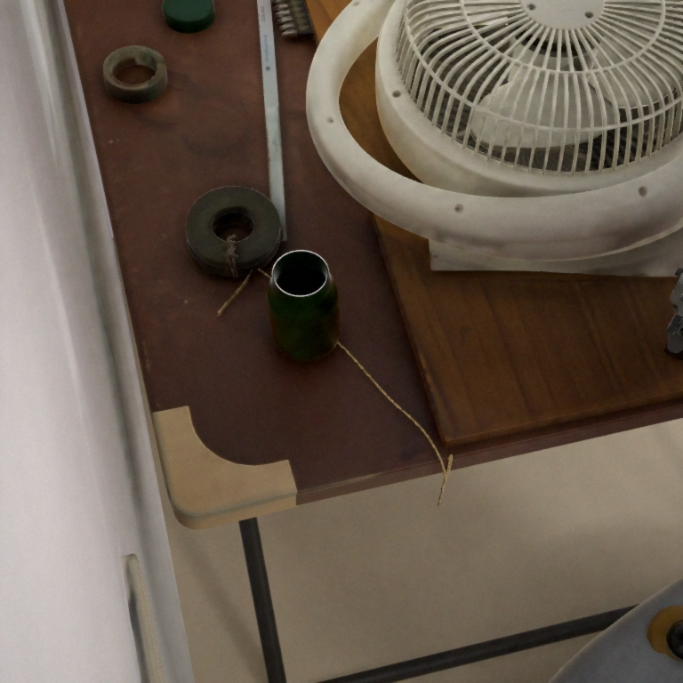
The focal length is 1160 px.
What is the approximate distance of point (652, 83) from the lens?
74.9 cm

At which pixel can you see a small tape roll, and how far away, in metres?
[159,84], 0.906 metres

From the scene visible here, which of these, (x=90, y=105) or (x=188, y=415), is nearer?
(x=188, y=415)

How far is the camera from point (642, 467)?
157.2 cm

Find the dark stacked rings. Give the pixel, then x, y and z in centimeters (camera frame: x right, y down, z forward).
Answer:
(256, 254), at (-6.0, -6.1, 82.0)

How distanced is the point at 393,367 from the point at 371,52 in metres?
0.287

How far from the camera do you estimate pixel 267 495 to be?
0.744m

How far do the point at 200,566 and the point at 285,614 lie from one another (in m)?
0.126

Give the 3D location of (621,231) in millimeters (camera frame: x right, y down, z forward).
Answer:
(186, -73, 771)

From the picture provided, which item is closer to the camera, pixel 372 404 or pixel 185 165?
pixel 372 404

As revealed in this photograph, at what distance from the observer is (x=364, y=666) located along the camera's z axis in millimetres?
1421

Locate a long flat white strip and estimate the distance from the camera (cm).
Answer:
(274, 174), 87.7 cm

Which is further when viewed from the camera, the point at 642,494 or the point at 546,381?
the point at 642,494

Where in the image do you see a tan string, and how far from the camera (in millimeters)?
[450, 460], 762 millimeters

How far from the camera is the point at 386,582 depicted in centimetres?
147.6

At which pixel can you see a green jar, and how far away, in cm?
(300, 273), 77.6 cm

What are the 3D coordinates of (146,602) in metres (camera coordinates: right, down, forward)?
(-0.088, 0.118, 0.525)

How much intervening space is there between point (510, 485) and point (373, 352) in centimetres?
79.8

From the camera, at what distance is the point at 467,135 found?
0.772 metres

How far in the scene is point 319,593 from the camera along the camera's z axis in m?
1.466

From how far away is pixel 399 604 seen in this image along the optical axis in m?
1.462

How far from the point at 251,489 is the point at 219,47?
0.393m
